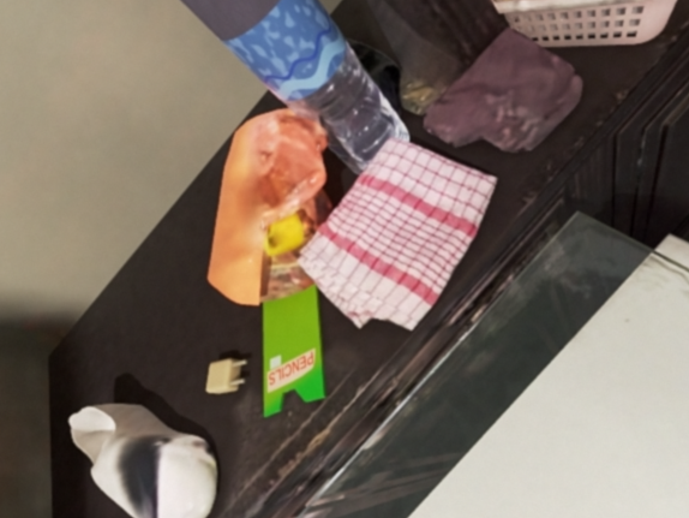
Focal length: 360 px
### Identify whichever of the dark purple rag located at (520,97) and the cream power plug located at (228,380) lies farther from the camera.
the cream power plug

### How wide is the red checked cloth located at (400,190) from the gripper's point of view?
171 millimeters

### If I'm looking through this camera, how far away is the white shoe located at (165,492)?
336 millimeters

